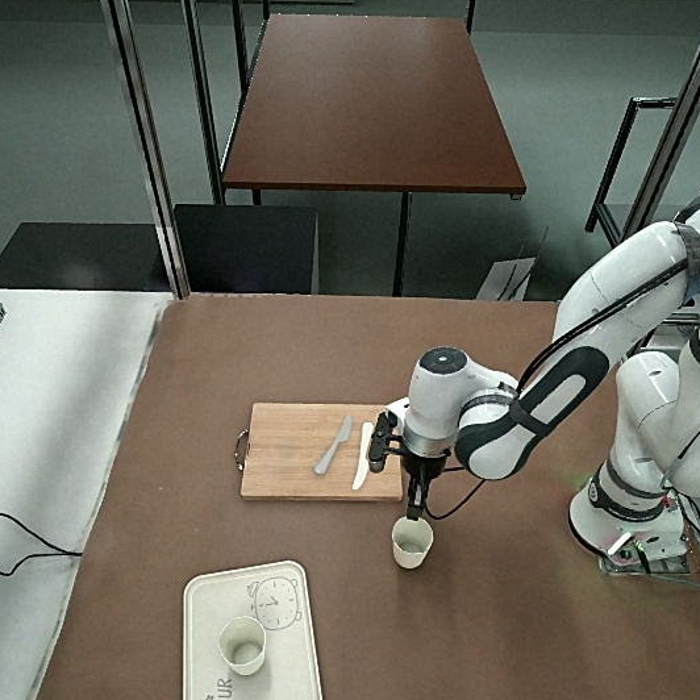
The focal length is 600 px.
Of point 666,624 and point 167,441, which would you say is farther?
point 167,441

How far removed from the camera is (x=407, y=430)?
3.213 feet

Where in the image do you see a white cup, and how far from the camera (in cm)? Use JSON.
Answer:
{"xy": [413, 541], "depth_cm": 118.9}

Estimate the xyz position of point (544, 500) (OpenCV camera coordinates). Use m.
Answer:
(0.406, 0.314, 1.267)

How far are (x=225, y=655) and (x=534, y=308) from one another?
1.170 meters

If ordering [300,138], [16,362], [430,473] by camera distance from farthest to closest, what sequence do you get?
[300,138] > [16,362] > [430,473]

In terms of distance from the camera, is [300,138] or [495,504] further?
[300,138]

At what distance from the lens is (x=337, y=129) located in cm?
240.0

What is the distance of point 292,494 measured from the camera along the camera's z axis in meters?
1.243

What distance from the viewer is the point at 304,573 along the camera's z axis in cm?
113.5

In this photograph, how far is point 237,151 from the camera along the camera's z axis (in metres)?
2.260

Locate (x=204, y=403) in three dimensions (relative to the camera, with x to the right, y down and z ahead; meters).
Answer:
(-0.343, 0.125, 1.427)

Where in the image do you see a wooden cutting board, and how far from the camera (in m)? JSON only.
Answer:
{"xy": [269, 469], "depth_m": 1.283}

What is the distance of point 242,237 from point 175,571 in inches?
45.38

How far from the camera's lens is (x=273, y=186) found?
2.125m

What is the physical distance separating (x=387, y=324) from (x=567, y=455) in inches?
22.22

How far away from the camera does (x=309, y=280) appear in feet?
6.032

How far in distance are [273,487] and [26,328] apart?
0.855m

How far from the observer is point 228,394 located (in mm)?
1448
